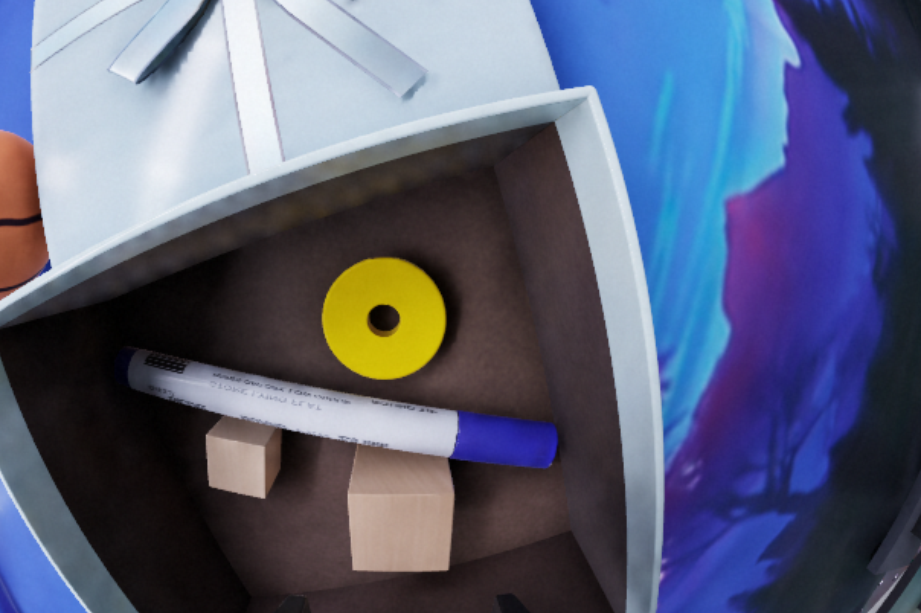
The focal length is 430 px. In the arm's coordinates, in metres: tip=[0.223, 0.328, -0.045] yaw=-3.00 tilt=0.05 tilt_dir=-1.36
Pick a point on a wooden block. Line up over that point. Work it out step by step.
Wooden block: at (413, 535)
Going straight down, the gripper lands at: (401, 534)
Gap right in the image ≈ 0.004 m
Gap up in the image ≈ -0.001 m
Image right, in the arm's axes = (cos(yaw), sin(yaw)) = (cos(-3.00), sin(-3.00)) = (-0.990, -0.141)
Image up, in the arm's axes = (-sin(yaw), cos(yaw)) = (0.141, -0.990)
Move = gap right × image right + gap up × image up = 0.004 × (-0.990, -0.141) + (-0.001) × (0.141, -0.990) = (-0.004, 0.000) m
Goal = tip + move = (0.223, 0.328) + (-0.004, 0.000) = (0.219, 0.328) m
Distance to move = √((-0.004)² + 0.000²) = 0.004 m
Already lined up (within 0.02 m)? 0.004 < 0.02, so yes
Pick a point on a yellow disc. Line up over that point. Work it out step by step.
Yellow disc: at (386, 273)
Going straight down, the gripper lands at: (401, 534)
Gap right in the image ≈ -0.004 m
Gap up in the image ≈ 0.071 m
Image right, in the arm's axes = (cos(yaw), sin(yaw)) = (cos(-3.00), sin(-3.00)) = (-0.990, -0.141)
Image up, in the arm's axes = (-sin(yaw), cos(yaw)) = (0.141, -0.990)
Move = gap right × image right + gap up × image up = -0.004 × (-0.990, -0.141) + 0.071 × (0.141, -0.990) = (0.014, -0.070) m
Goal = tip + move = (0.223, 0.328) + (0.014, -0.070) = (0.237, 0.258) m
Distance to move = √(0.014² + (-0.070)²) = 0.071 m
Already lined up (within 0.02 m)? 0.071 ≥ 0.02, so no
